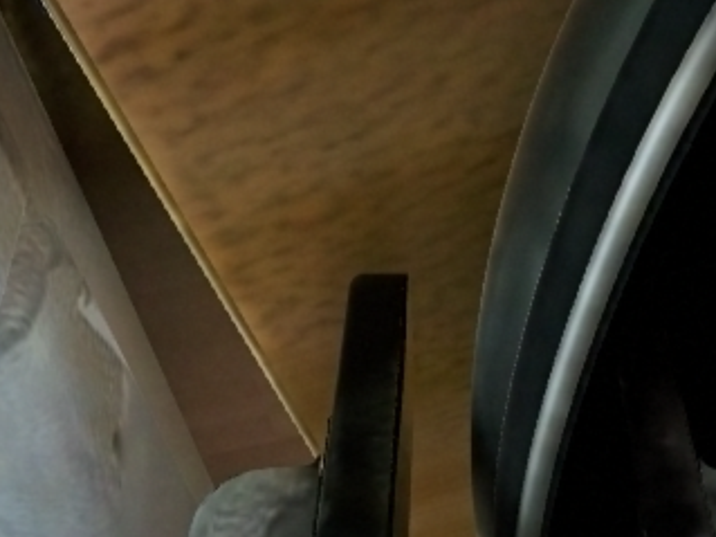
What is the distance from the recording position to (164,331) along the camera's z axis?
1.414 m

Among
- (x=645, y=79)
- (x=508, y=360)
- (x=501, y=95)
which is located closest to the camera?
(x=645, y=79)

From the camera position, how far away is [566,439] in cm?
8.0

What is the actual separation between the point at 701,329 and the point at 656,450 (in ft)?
0.151

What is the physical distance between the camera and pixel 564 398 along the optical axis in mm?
76

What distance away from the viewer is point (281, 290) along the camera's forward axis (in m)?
0.126

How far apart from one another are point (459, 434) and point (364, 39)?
0.069 m

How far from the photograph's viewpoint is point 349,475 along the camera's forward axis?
9.2cm

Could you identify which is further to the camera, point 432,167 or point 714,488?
point 432,167

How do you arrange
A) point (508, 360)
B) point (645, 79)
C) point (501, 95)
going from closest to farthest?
point (645, 79), point (508, 360), point (501, 95)

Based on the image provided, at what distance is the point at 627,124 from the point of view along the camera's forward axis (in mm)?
66

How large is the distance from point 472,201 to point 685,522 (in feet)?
0.160

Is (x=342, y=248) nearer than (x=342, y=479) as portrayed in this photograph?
No

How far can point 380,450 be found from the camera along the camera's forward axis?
3.68 inches

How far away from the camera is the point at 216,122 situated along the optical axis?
109 millimetres

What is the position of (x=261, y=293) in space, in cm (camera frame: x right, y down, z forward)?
(-1.2, 0.3, 12.6)

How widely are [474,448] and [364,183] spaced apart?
1.35 inches

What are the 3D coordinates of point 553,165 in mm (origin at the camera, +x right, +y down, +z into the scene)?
(15, -8, 76)

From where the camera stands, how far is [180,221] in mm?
117

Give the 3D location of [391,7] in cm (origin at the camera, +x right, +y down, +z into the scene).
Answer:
(0.4, -2.7, 10.1)

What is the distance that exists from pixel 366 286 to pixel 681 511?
0.042 meters
